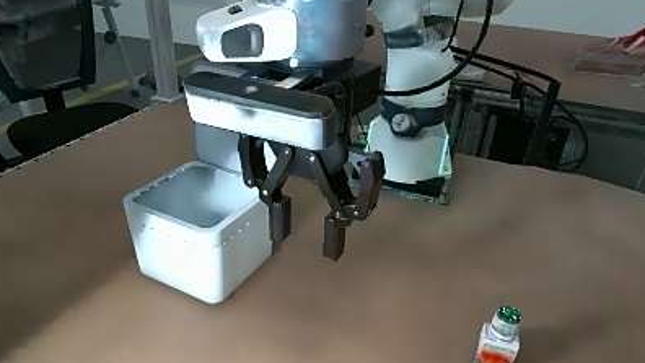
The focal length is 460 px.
Q1. How far off is the office chair located at [39, 7] from whoever took this picture?
A1. About 1852 mm.

Q2. Depth of the spot at pixel [321, 122] from the viewer?
A2. Maybe 308 mm.

Q3. How far into the scene is the spot at pixel [305, 332], counting from the camera?
A3. Looks like 551 mm.

